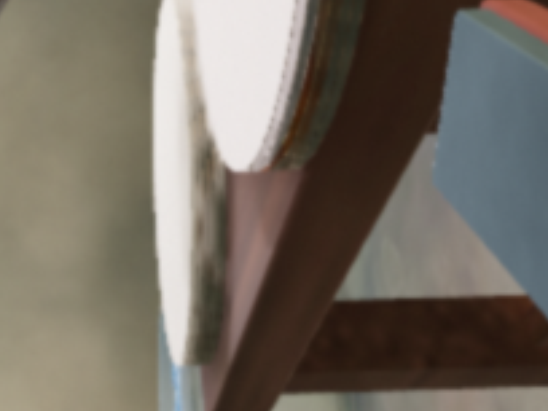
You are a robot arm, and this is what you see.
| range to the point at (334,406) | 128.2cm. |
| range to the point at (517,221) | 8.6cm. |
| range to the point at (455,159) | 9.8cm. |
